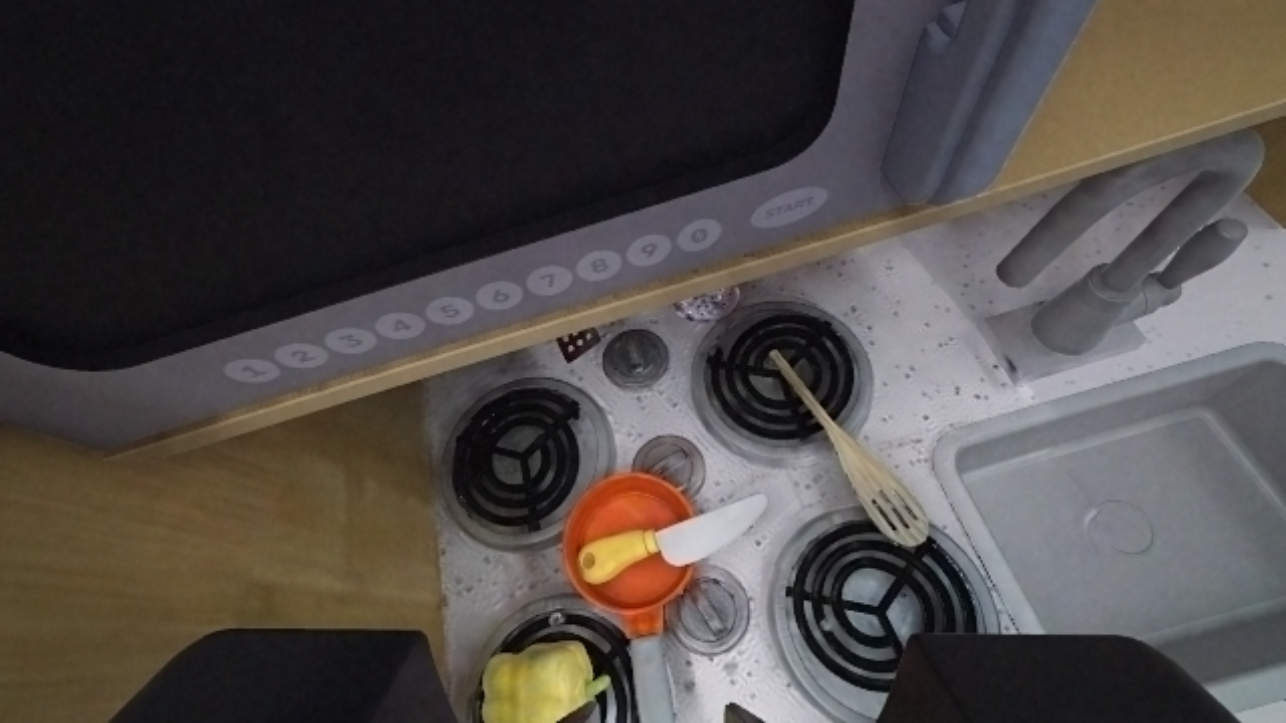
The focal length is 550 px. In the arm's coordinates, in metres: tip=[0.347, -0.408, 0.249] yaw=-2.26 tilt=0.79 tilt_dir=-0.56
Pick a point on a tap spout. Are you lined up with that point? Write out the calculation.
Tap spout: at (1045, 242)
Going straight down, the gripper lands at: (706, 669)
Error right in the image ~ 0.181 m
Error up in the image ~ 0.193 m
Image right, in the arm's axes = (cos(yaw), sin(yaw)) = (cos(-2.26), sin(-2.26)) = (-0.636, -0.772)
Image up, in the arm's axes = (-sin(yaw), cos(yaw)) = (0.772, -0.636)
Move = error right * image right + error up * image up = 0.181 * (-0.636, -0.772) + 0.193 * (0.772, -0.636) = (0.034, -0.262) m
New position = tip + move = (0.347, -0.408) + (0.034, -0.262) = (0.381, -0.670) m
Distance to move = sqrt(0.034**2 + (-0.262)**2) = 0.264 m
Lined up (within 0.02 m)? 0.264 >= 0.02, so no
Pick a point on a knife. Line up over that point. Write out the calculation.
Knife: at (605, 557)
Going straight down, the gripper lands at: (706, 669)
Error right in the image ~ -0.060 m
Error up in the image ~ 0.063 m
Image right, in the arm's axes = (cos(yaw), sin(yaw)) = (cos(-2.26), sin(-2.26)) = (-0.636, -0.772)
Image up, in the arm's axes = (-sin(yaw), cos(yaw)) = (0.772, -0.636)
Move = error right * image right + error up * image up = -0.060 * (-0.636, -0.772) + 0.063 * (0.772, -0.636) = (0.087, 0.006) m
New position = tip + move = (0.347, -0.408) + (0.087, 0.006) = (0.434, -0.402) m
Distance to move = sqrt(0.087**2 + 0.006**2) = 0.087 m
Lined up to begin with (within 0.02 m)? 0.087 >= 0.02, so no
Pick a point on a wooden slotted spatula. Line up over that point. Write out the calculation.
Wooden slotted spatula: at (869, 472)
Going straight down, the gripper lands at: (706, 669)
Error right in the image ~ 0.111 m
Error up in the image ~ 0.115 m
Image right, in the arm's axes = (cos(yaw), sin(yaw)) = (cos(-2.26), sin(-2.26)) = (-0.636, -0.772)
Image up, in the arm's axes = (-sin(yaw), cos(yaw)) = (0.772, -0.636)
Move = error right * image right + error up * image up = 0.111 * (-0.636, -0.772) + 0.115 * (0.772, -0.636) = (0.018, -0.159) m
New position = tip + move = (0.347, -0.408) + (0.018, -0.159) = (0.365, -0.567) m
Distance to move = sqrt(0.018**2 + (-0.159)**2) = 0.160 m
Lined up to begin with (within 0.02 m)? 0.160 >= 0.02, so no
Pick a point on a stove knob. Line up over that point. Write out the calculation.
Stove knob: at (702, 619)
Going straight down, the gripper lands at: (706, 669)
Error right in the image ~ -0.001 m
Error up in the image ~ 0.028 m
Image right, in the arm's axes = (cos(yaw), sin(yaw)) = (cos(-2.26), sin(-2.26)) = (-0.636, -0.772)
Image up, in the arm's axes = (-sin(yaw), cos(yaw)) = (0.772, -0.636)
Move = error right * image right + error up * image up = -0.001 * (-0.636, -0.772) + 0.028 * (0.772, -0.636) = (0.022, -0.017) m
New position = tip + move = (0.347, -0.408) + (0.022, -0.017) = (0.369, -0.425) m
Distance to move = sqrt(0.022**2 + (-0.017)**2) = 0.028 m
Lined up to begin with (within 0.02 m)? 0.028 >= 0.02, so no
